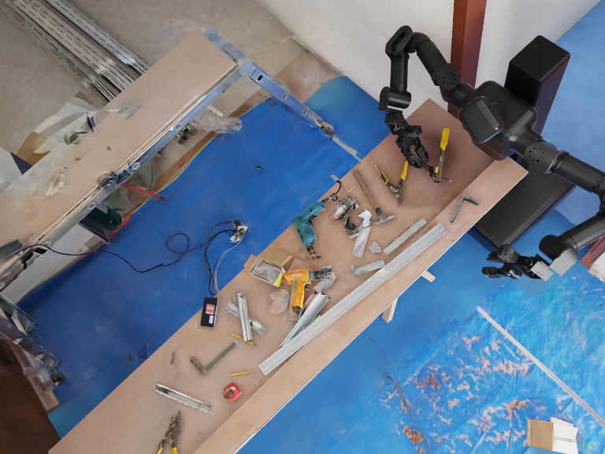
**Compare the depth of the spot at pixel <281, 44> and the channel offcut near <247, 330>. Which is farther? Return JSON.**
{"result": "spot at pixel <281, 44>"}

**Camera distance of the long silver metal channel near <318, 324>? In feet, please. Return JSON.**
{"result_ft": 7.4}

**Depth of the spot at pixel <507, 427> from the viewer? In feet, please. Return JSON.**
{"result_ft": 8.5}

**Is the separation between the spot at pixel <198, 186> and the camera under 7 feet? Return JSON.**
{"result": false}

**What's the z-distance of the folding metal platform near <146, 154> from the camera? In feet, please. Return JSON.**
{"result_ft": 8.3}

